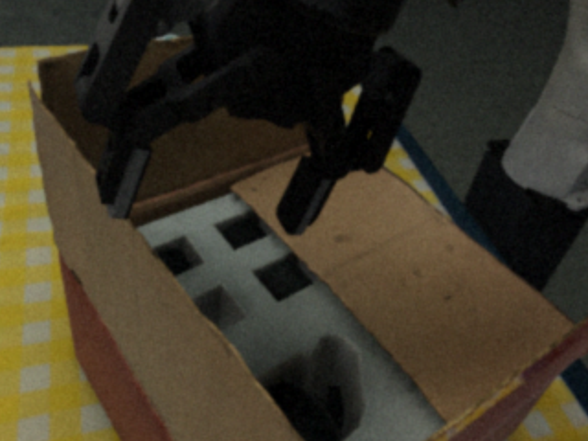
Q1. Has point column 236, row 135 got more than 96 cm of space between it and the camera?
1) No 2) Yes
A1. 1

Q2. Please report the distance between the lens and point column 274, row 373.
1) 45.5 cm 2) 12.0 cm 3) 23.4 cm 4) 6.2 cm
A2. 1

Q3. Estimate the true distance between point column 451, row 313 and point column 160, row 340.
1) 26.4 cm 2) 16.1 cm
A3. 1

